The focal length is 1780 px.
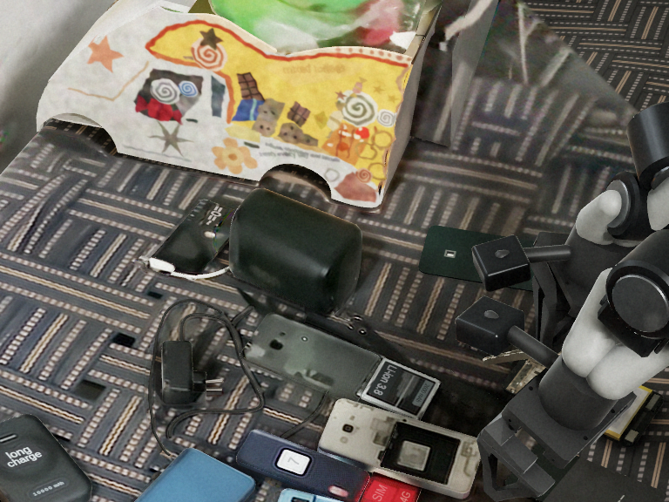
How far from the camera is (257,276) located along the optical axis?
174.2cm

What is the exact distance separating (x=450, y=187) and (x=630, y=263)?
2.120 feet

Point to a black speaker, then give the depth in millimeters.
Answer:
(274, 237), 1702 millimeters

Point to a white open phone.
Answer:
(427, 453)

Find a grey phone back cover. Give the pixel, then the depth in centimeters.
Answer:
(307, 349), 171.1 centimeters

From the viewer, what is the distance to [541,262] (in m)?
1.61

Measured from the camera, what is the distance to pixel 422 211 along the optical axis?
73.75 inches

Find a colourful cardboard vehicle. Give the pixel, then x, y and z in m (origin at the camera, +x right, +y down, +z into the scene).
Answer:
[187, 91], at (-0.151, -0.163, 1.827)

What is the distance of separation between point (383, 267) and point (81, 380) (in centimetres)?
33.8

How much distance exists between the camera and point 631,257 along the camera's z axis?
126.8 cm

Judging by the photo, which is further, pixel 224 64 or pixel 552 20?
pixel 552 20

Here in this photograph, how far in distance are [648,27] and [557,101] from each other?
0.823 feet

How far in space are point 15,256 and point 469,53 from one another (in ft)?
1.84

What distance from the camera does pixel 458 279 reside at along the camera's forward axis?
1.79 m

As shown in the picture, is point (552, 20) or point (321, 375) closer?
point (321, 375)

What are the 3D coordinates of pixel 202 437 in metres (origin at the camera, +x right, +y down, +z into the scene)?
(-0.120, 0.169, 1.622)

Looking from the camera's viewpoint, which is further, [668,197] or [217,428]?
[217,428]

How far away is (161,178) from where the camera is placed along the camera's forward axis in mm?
1903

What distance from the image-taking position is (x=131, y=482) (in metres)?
1.57

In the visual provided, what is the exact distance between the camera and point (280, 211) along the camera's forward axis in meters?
1.72

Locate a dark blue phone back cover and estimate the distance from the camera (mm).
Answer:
(340, 477), 1600 mm

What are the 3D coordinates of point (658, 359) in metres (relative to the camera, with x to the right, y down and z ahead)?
(0.243, 0.081, 1.332)
